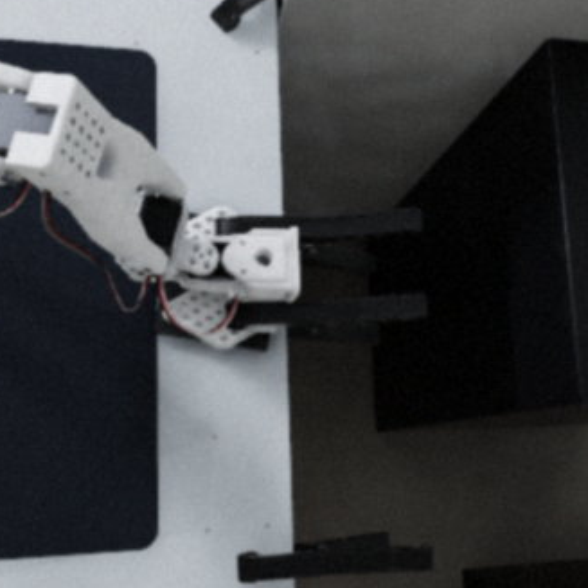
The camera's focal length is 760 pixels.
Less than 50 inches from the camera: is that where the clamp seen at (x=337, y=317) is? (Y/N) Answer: Y
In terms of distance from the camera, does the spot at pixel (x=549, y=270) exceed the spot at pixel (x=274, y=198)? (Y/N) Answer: Y
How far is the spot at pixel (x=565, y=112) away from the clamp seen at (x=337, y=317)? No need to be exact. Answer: 14 inches
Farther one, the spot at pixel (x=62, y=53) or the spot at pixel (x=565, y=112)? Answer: the spot at pixel (x=565, y=112)
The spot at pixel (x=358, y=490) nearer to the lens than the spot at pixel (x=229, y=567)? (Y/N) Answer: N
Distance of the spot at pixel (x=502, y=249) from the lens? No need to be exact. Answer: 34 inches
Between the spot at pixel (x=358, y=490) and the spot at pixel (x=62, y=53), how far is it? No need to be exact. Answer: 37 inches
